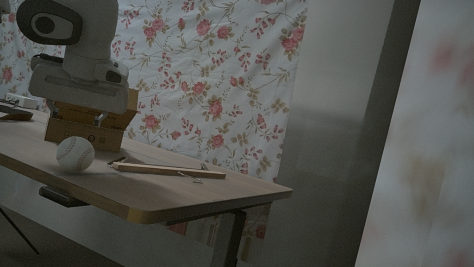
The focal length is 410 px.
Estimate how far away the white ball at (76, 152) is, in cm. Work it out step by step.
Real size ≈ 7.1 cm
Endpoints: (62, 167), (88, 141)
Apparent size = sqrt((88 - 62)^2 + (167 - 141)^2) = 37 px
Depth = focal length * real size / apparent size = 410 * 7.1 / 37 = 78.7 cm
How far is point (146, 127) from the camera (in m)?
1.648
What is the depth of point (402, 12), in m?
1.901
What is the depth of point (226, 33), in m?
1.534
